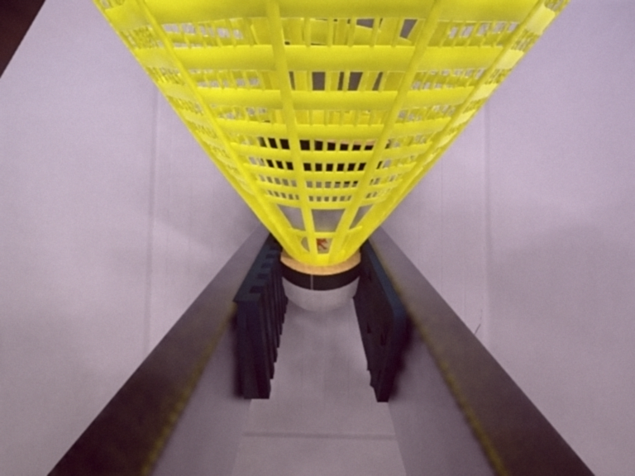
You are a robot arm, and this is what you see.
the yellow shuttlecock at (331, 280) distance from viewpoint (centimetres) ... 5.3
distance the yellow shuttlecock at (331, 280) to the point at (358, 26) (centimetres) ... 4.4
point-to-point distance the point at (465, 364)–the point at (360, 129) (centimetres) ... 2.8
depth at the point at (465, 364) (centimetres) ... 2.5
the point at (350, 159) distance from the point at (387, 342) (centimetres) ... 3.0
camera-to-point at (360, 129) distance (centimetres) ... 2.2
